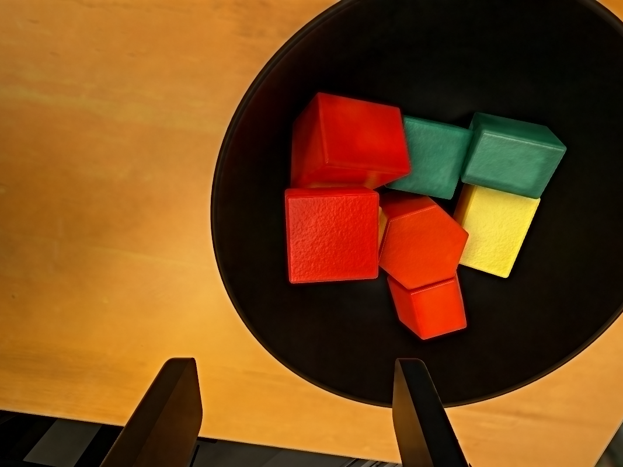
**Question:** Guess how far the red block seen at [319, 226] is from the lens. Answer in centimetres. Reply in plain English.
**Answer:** The red block seen at [319, 226] sits about 13.5 cm away.

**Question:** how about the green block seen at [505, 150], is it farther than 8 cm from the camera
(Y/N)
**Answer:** Y

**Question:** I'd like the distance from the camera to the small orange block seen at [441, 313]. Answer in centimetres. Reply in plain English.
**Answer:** Close to 16.6 cm.

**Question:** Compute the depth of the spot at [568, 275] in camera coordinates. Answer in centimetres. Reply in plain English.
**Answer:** Approximately 16.4 cm.

